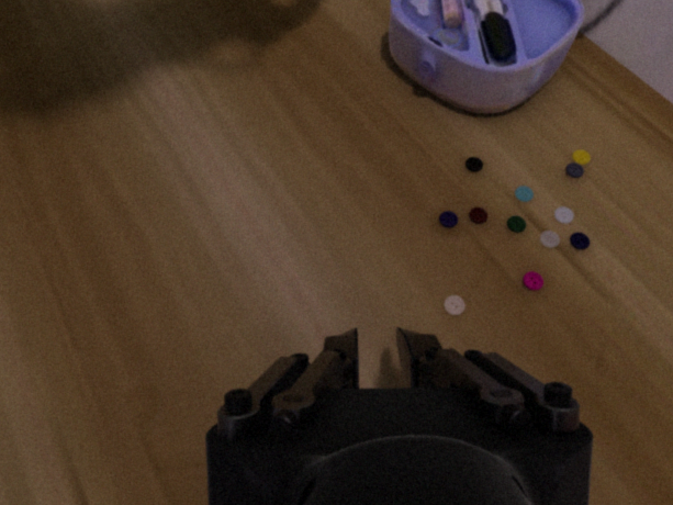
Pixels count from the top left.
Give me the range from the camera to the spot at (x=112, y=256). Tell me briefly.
From the viewpoint of this photo, the spot at (x=112, y=256) is 288 mm away.
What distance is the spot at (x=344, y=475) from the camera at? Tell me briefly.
The spot at (x=344, y=475) lies at roughly 84 mm from the camera.
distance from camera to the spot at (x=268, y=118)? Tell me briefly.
The spot at (x=268, y=118) is at a depth of 335 mm.
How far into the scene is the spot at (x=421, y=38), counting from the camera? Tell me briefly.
The spot at (x=421, y=38) is at a depth of 309 mm.
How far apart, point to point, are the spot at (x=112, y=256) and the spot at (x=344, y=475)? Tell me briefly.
The 3D distance between the spot at (x=112, y=256) and the spot at (x=344, y=475) comes to 244 mm.
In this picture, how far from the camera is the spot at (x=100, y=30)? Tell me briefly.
Looking through the camera, the spot at (x=100, y=30) is about 383 mm away.
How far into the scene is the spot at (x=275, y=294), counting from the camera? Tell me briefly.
From the lens, the spot at (x=275, y=294) is about 272 mm away.
